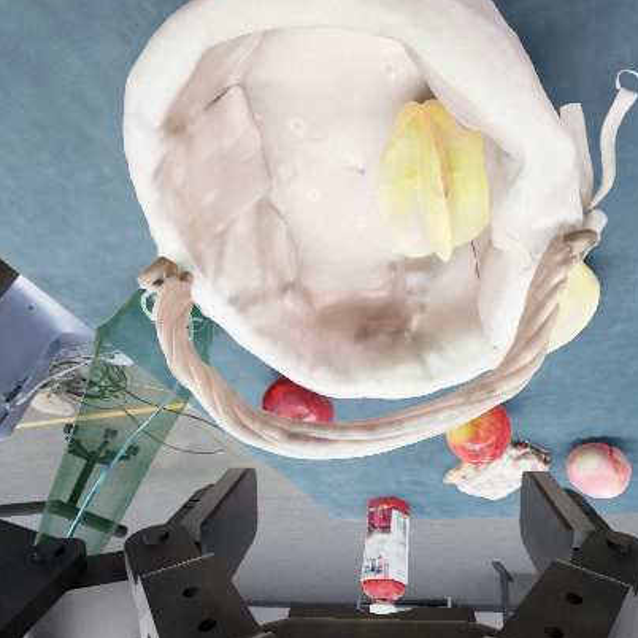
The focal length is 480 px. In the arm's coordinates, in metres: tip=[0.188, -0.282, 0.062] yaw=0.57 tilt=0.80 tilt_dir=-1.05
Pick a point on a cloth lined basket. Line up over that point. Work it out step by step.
Cloth lined basket: at (337, 30)
Going straight down, the gripper lands at: (392, 430)
Error right in the picture ~ -0.039 m
Error up in the picture ~ 0.051 m
Picture right, in the arm's axes = (cos(yaw), sin(yaw)) = (cos(0.57), sin(0.57)) = (0.842, 0.540)
Picture up, in the arm's axes = (-sin(yaw), cos(yaw)) = (-0.540, 0.842)
Move = error right * picture right + error up * picture up = -0.039 * (0.842, 0.540) + 0.051 * (-0.540, 0.842) = (-0.060, 0.022) m
New position = tip + move = (0.188, -0.282) + (-0.060, 0.022) = (0.128, -0.260) m
Length of the move = sqrt((-0.060)**2 + 0.022**2) = 0.064 m
Lined up before the move (within 0.02 m)? 0.064 >= 0.02, so no
